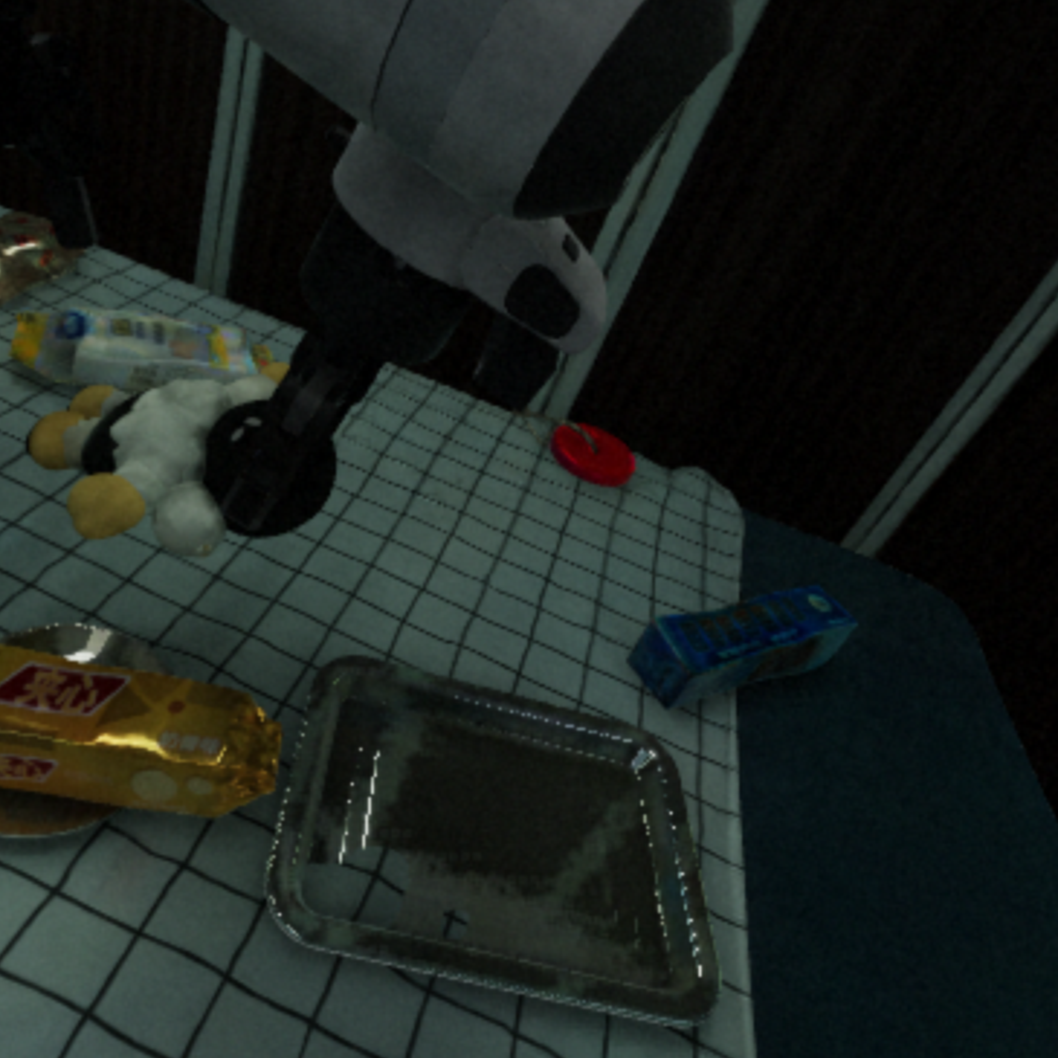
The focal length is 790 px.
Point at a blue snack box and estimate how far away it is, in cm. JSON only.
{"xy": [792, 621], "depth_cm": 63.3}
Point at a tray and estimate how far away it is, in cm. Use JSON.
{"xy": [491, 778], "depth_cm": 49.2}
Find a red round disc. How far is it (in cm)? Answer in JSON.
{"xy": [586, 444], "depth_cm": 83.2}
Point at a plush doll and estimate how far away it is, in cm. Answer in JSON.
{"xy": [152, 450], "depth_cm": 39.5}
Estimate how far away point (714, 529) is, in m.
0.799
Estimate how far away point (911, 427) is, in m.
0.917
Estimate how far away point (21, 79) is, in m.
0.365
